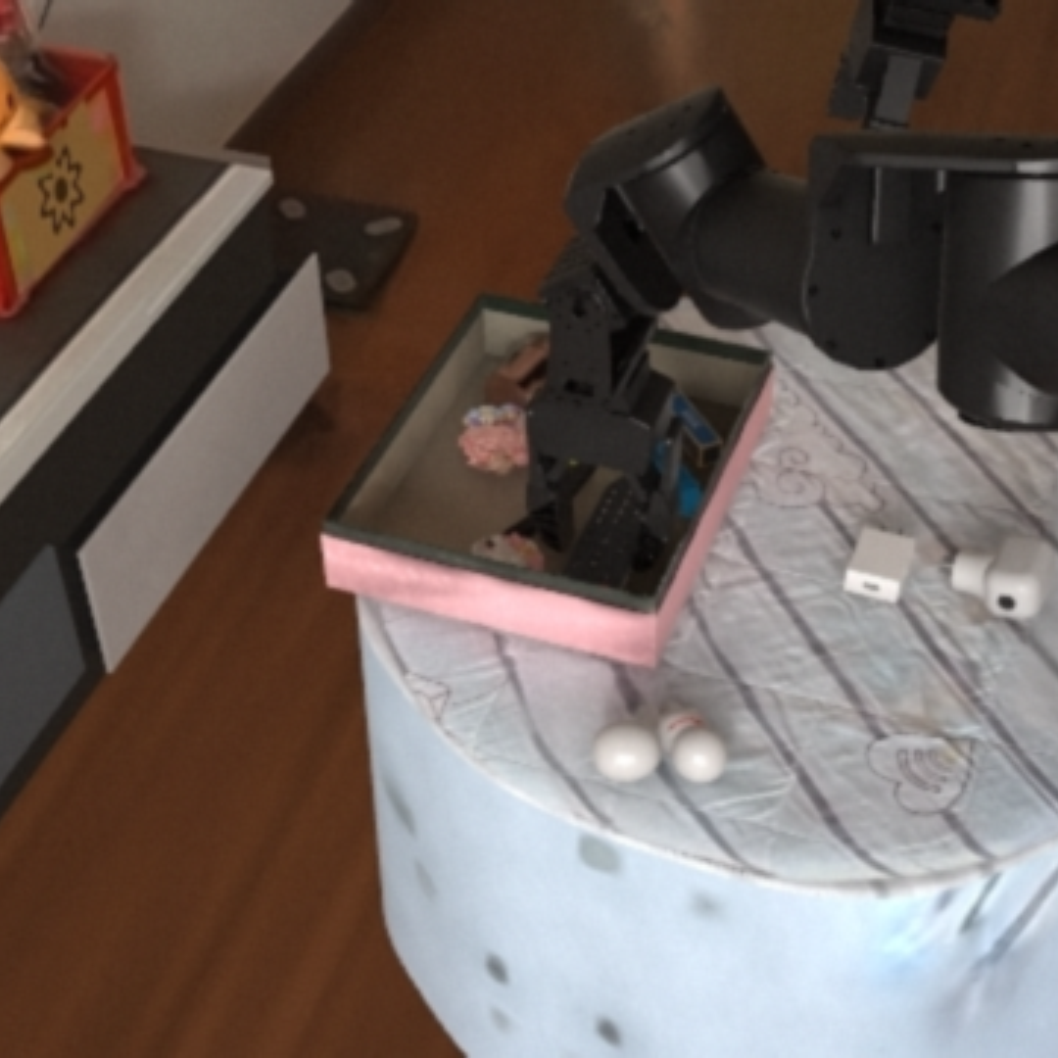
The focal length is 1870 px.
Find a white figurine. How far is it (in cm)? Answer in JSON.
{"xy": [639, 753], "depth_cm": 114.4}
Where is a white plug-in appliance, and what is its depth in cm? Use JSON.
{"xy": [1027, 571], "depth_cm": 123.0}
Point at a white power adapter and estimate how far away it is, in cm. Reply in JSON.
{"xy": [874, 562], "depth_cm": 127.2}
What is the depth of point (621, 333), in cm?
120.5
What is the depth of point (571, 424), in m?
1.200
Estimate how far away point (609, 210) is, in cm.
108.8
